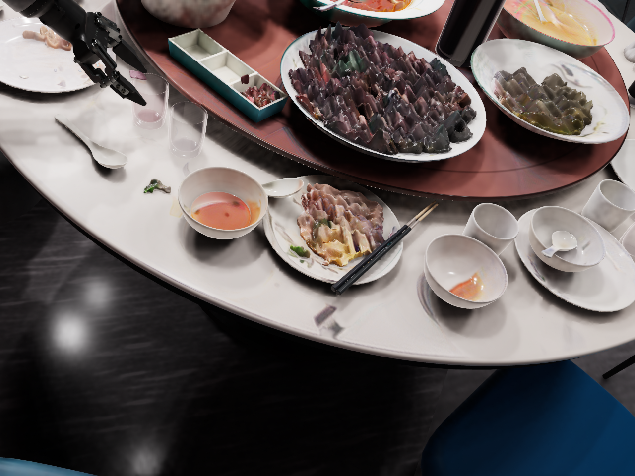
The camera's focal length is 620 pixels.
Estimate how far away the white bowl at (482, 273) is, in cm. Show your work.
True size ≈ 11.9 cm
Edge pixels: (425, 252), (504, 292)
Apparent size = √((504 − 425)² + (292 − 252)²) = 89 px
Depth = focal length × true size ÷ apparent size = 620 × 11.9 ÷ 89 = 82.9 cm
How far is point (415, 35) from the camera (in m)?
1.28
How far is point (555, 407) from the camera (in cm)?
119.8
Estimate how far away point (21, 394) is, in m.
1.43
